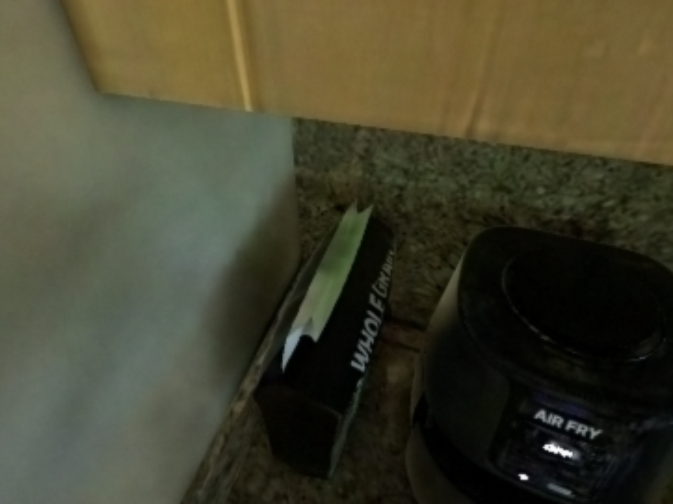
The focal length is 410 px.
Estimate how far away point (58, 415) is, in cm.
29.8
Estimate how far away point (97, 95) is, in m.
0.279
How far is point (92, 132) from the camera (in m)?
0.280
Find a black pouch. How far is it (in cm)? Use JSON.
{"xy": [343, 272], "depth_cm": 48.1}
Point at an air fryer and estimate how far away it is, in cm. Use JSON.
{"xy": [543, 400], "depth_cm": 37.1}
